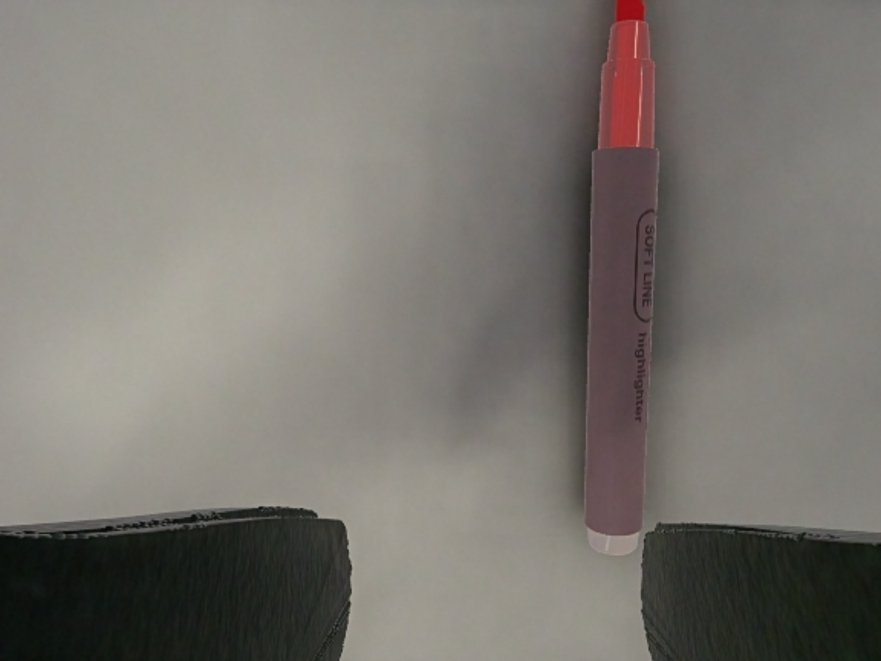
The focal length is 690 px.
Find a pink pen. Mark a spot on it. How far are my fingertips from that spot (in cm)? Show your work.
Where the fingertips would meet: pixel (477, 507), depth ≈ 8.6 cm
Pink pen: pixel (632, 159), depth ≈ 11.9 cm
Forward = object depth - fingertip depth = 11.9 - 8.6 = 3.3 cm
Right of the fingertips ≈ 2.6 cm
Down from the fingertips ≈ -5.1 cm
Total distance = sqrt(forward^2 + right^2 + down^2) = sqrt(3.3^2 + 2.6^2 + (-5.1)^2) = 6.6 cm
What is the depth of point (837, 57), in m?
0.130
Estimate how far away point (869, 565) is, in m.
0.036
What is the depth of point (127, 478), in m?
0.134
